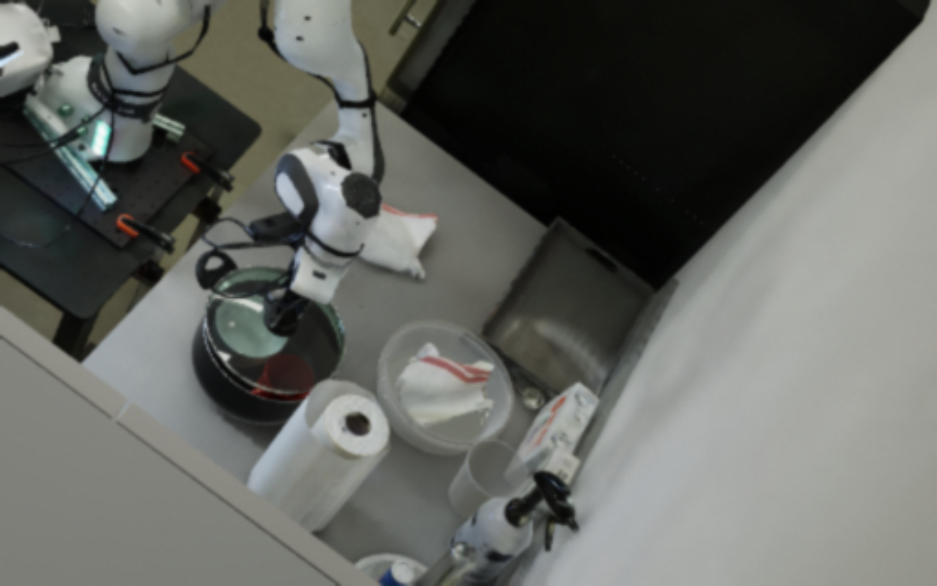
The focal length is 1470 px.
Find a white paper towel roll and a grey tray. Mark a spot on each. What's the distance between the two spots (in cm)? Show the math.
White paper towel roll: pixel (293, 471), depth ≈ 225.6 cm
Grey tray: pixel (584, 339), depth ≈ 294.8 cm
Offset in the image plane ≈ 53.3 cm
Depth offset = 294.8 − 225.6 = 69.2 cm
Total distance = √(offset in the image plane² + depth offset²) = √(53.3² + 69.2²) = 87.3 cm
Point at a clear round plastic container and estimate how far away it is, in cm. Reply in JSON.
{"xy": [427, 445], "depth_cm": 258.6}
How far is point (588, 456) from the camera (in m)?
2.646
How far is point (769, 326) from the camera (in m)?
2.071
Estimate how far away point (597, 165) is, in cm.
303.1
